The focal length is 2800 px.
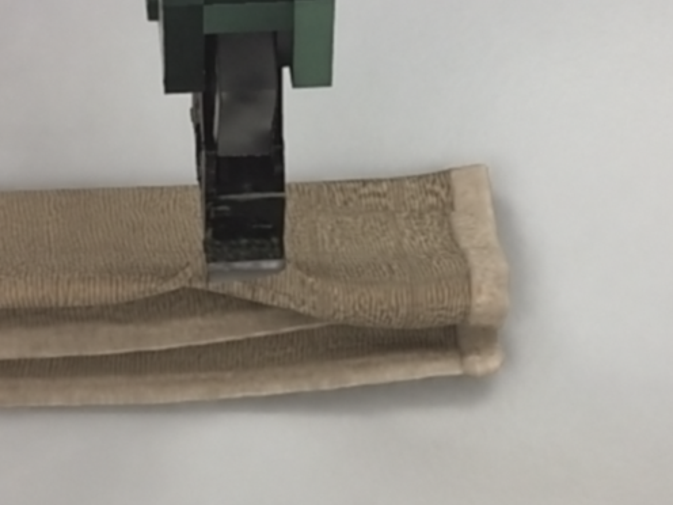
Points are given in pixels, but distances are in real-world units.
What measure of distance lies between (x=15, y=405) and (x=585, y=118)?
10.26 inches

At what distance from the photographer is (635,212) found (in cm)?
110.8

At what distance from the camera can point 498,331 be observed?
3.533 feet

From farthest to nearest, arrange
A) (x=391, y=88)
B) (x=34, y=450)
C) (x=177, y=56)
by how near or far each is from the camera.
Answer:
(x=391, y=88) → (x=34, y=450) → (x=177, y=56)

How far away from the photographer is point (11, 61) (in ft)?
3.71

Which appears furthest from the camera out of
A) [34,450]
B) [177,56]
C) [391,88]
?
[391,88]

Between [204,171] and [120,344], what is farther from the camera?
[120,344]

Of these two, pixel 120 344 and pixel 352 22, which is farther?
pixel 352 22

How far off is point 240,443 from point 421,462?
0.223 feet

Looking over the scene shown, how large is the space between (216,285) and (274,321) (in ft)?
0.15

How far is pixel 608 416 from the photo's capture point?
3.479 feet

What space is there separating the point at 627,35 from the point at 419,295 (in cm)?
17.9

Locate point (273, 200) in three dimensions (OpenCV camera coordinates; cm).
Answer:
(-2.1, -1.8, 94.8)

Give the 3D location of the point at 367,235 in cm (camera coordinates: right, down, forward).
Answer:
(1.2, -0.7, 107.7)

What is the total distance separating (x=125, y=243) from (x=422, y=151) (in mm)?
134

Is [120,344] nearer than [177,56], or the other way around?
[177,56]

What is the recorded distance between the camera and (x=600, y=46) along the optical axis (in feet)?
3.77

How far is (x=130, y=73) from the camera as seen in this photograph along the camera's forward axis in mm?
1131

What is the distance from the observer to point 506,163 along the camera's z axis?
1.12 meters

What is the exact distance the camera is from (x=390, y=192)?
1.09 m

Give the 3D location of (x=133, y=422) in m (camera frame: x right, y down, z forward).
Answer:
(-0.076, 0.064, 1.050)

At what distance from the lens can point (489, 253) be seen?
1061 mm

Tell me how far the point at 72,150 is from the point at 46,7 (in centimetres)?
7.0
